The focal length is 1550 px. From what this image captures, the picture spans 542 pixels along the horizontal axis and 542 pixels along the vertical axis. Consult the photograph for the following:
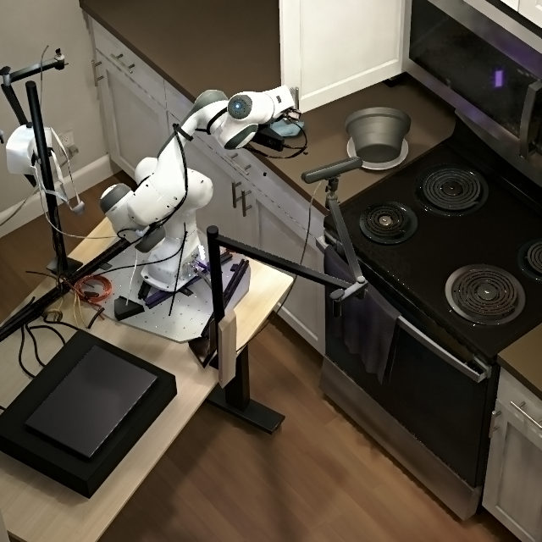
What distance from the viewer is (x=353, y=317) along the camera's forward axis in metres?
4.98

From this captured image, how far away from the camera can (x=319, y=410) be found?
18.353 ft

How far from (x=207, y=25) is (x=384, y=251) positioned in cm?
126.0

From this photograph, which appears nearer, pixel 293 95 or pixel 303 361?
pixel 293 95

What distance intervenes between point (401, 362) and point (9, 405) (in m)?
1.30

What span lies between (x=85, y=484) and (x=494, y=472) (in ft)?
4.54

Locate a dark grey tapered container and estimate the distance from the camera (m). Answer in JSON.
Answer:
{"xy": [367, 133], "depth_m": 5.002}

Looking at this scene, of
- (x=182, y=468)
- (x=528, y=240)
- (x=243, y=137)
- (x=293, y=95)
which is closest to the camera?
(x=243, y=137)

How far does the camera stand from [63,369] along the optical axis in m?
4.62

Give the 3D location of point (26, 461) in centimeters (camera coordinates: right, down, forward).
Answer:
(-70.5, 55.1, 448.1)

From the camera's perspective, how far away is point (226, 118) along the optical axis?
4.24m

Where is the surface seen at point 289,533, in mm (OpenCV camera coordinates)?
(62, 889, 5251)

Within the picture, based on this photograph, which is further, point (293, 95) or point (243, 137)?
point (293, 95)

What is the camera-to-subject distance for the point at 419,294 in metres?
4.74

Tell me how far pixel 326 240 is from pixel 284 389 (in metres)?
0.86

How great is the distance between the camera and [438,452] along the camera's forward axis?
203.80 inches

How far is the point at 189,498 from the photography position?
535.6cm

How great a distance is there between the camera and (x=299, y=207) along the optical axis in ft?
16.95

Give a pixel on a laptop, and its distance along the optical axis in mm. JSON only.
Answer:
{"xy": [102, 400], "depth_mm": 4512}
